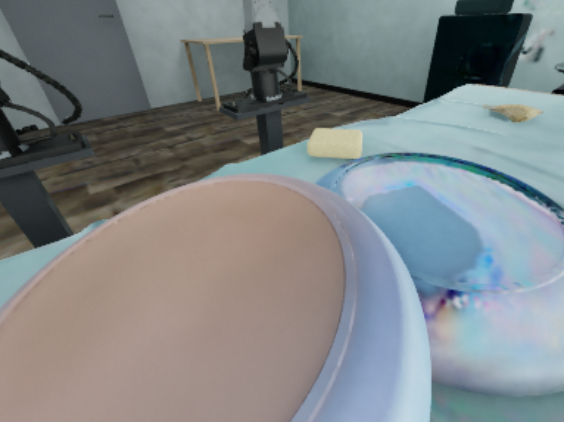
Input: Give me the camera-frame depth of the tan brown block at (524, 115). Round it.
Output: 17 in.
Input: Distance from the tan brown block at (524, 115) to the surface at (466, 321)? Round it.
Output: 20 in.
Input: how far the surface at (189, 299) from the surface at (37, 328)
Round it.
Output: 3 in.
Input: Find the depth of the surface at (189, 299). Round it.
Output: 6 in.
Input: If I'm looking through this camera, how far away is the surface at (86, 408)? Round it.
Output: 5 in.
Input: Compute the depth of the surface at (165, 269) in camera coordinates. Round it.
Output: 6 in.
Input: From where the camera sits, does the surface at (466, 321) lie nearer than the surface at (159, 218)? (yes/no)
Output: Yes.
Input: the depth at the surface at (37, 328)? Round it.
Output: 6 in.
